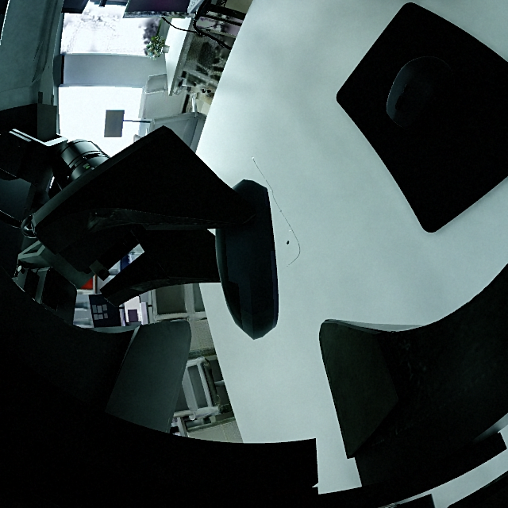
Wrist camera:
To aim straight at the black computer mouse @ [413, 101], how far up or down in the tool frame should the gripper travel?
up: 12 cm
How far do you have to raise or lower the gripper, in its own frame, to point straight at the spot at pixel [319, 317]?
down: 21 cm
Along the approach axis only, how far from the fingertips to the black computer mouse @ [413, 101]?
approximately 17 cm
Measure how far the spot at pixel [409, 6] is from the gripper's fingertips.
approximately 42 cm
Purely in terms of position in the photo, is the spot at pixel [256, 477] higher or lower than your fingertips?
lower
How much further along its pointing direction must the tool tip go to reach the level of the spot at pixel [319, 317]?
approximately 21 cm
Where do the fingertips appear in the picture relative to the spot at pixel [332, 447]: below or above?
above
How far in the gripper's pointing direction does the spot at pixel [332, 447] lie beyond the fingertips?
approximately 5 cm
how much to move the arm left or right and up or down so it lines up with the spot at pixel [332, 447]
right: 14 cm, down: 40 cm
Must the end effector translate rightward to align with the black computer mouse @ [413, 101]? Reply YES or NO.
YES
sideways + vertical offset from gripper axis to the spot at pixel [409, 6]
right: 21 cm, up: 27 cm
